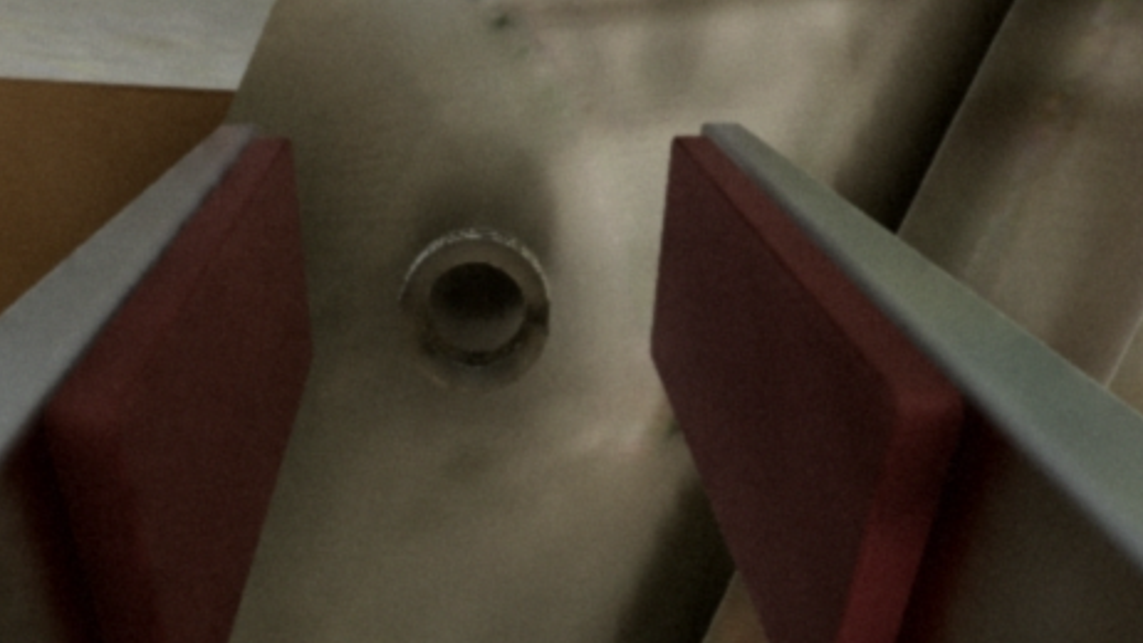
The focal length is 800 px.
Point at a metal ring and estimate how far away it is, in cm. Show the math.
Location: (411, 315)
Edge pixels: (475, 228), (475, 392)
Size in the image = 392 - 228 = 164 px
Actual size ~ 2.0 cm
Distance = focal length * actual size / size in the image = 800 * 2.0 / 164 = 9.8 cm
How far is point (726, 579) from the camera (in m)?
0.11
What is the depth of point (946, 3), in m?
0.11
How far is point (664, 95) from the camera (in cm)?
10.6
